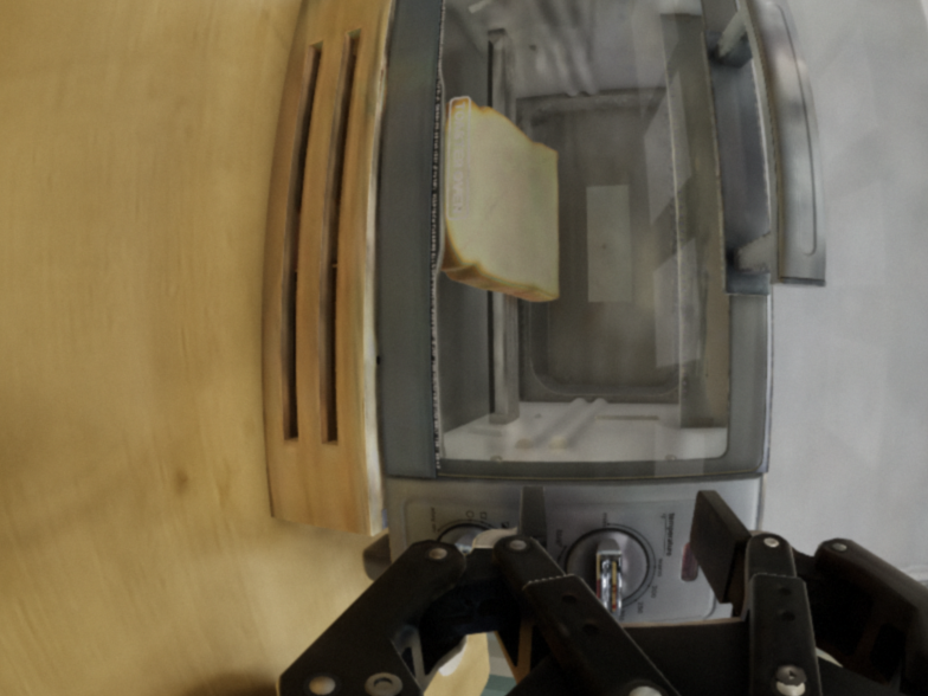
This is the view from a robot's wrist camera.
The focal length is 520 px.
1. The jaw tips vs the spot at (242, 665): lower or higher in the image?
Higher
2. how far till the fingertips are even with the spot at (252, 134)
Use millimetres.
About 77 mm
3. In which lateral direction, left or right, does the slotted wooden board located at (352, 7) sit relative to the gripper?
Left
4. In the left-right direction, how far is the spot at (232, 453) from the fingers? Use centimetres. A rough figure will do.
Left by 17 cm
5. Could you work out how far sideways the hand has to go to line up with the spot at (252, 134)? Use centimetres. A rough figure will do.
Left by 17 cm
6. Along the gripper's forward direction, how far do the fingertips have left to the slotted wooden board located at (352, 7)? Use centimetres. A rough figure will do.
About 9 cm
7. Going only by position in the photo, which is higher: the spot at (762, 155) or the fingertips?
The spot at (762, 155)
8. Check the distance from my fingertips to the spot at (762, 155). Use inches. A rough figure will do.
About 7 in
